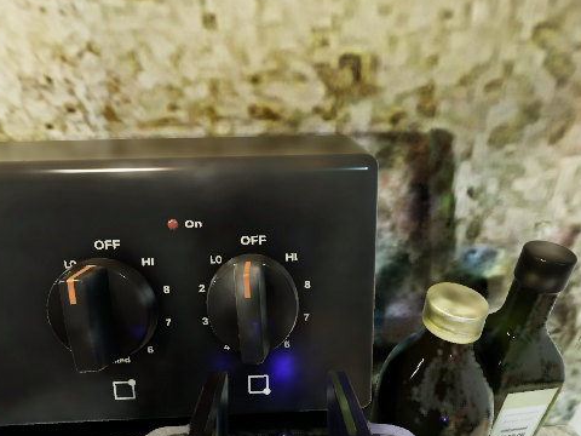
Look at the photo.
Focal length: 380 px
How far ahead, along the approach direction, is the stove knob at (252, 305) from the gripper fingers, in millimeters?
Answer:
Around 39 mm to go.
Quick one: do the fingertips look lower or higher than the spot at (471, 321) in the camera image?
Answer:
The fingertips are lower in the camera image.
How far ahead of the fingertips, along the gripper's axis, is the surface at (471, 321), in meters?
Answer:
Estimated 0.088 m.
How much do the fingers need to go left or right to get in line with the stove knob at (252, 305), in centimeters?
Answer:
Roughly 1.1 cm to the left.
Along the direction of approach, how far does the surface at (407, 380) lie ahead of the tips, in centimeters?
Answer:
Still 11.4 cm.
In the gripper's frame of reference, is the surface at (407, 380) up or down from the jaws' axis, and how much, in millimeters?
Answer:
Move the gripper 51 mm down.
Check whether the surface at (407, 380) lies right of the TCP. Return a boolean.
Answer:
True
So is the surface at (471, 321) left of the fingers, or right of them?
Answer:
It's right for the surface at (471, 321).
